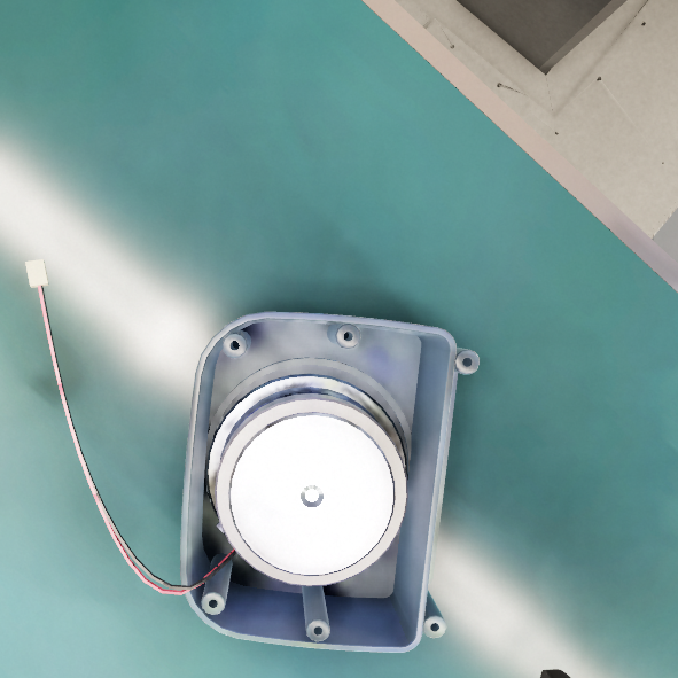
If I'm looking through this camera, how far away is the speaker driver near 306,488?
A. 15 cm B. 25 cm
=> A
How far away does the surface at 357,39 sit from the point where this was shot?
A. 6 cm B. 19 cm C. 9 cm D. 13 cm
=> B
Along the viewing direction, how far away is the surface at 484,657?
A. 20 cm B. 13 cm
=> A
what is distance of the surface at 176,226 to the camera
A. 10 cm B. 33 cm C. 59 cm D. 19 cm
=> D
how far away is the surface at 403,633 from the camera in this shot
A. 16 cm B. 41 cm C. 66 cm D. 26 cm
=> A
